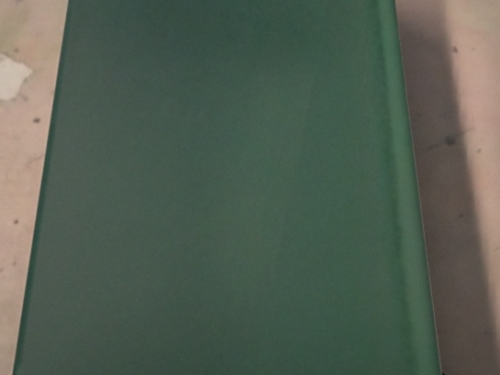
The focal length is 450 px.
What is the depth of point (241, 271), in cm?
7.7
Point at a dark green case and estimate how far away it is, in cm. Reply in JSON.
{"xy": [308, 354], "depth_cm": 7.3}
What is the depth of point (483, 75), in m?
0.141
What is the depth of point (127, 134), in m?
0.086
